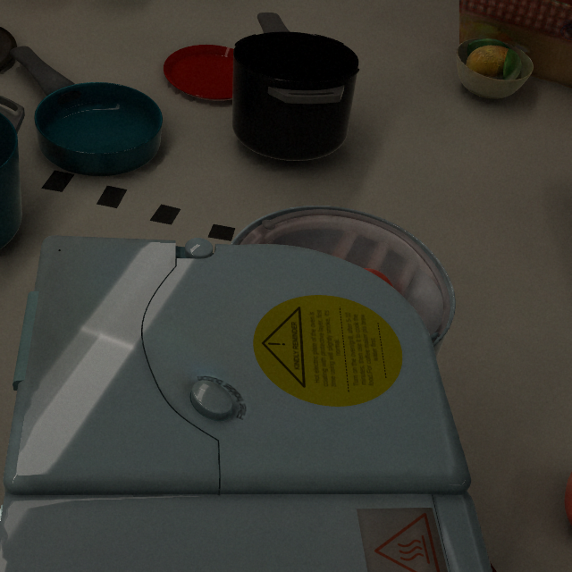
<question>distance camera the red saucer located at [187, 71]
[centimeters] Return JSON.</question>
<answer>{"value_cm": 91.5}</answer>
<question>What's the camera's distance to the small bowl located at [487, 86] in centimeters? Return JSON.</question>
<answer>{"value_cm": 92.0}</answer>
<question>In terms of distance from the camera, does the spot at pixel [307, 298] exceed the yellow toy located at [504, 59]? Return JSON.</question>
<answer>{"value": false}</answer>
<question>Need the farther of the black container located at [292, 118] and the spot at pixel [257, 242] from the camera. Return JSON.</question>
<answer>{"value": "black container located at [292, 118]"}</answer>
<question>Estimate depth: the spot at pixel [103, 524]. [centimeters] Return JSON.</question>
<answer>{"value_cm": 32.0}</answer>
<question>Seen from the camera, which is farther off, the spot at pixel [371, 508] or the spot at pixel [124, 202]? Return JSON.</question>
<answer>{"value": "spot at pixel [124, 202]"}</answer>
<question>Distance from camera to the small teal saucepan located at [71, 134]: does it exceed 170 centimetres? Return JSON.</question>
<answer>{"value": false}</answer>
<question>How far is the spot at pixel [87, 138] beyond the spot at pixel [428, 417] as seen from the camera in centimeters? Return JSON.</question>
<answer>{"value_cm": 44.3}</answer>
